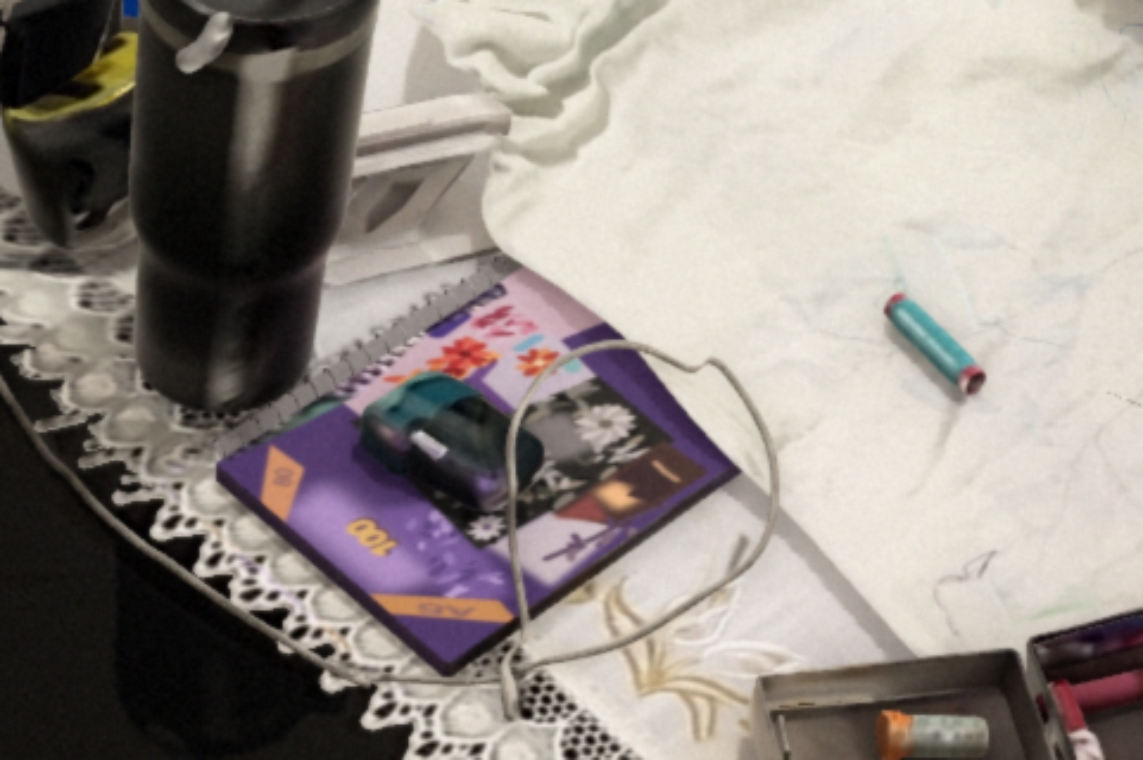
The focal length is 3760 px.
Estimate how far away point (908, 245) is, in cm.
177.0
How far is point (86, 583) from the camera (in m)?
1.569
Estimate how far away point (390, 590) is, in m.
1.570
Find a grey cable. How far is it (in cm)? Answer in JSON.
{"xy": [117, 526], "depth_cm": 158.7}
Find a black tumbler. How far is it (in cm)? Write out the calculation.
Pixel: (222, 226)
Edges: (128, 176), (346, 211)
Size in the image = sqrt((346 - 128)^2 + (211 - 176)^2) = 221 px
Physical size ≈ 9.2 cm
Distance from the camera = focal length * physical size / size in the image = 3760 * 9.2 / 221 = 156.5 cm
